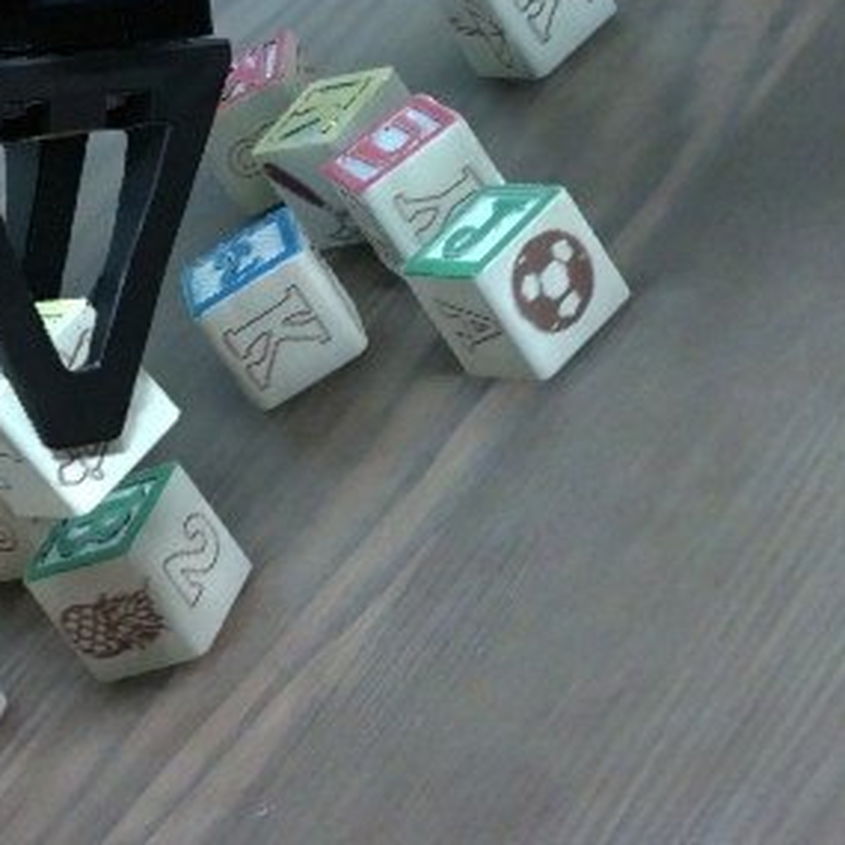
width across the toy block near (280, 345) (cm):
3.4
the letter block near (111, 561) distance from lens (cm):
77.8
